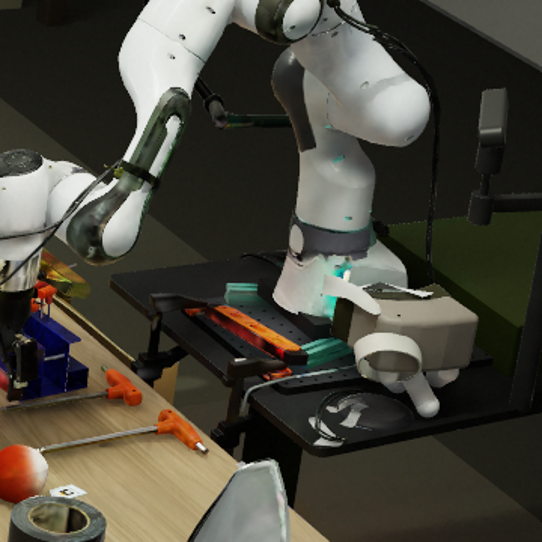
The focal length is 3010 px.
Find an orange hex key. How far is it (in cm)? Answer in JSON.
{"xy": [122, 383], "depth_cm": 444.2}
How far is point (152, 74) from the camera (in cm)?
401.4
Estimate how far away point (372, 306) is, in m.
4.238
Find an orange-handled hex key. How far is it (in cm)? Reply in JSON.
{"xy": [176, 428], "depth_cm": 433.4}
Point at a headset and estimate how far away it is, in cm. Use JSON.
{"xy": [359, 315], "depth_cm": 428.4}
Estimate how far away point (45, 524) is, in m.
4.026
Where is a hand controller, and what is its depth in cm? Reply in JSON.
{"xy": [387, 339], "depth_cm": 421.9}
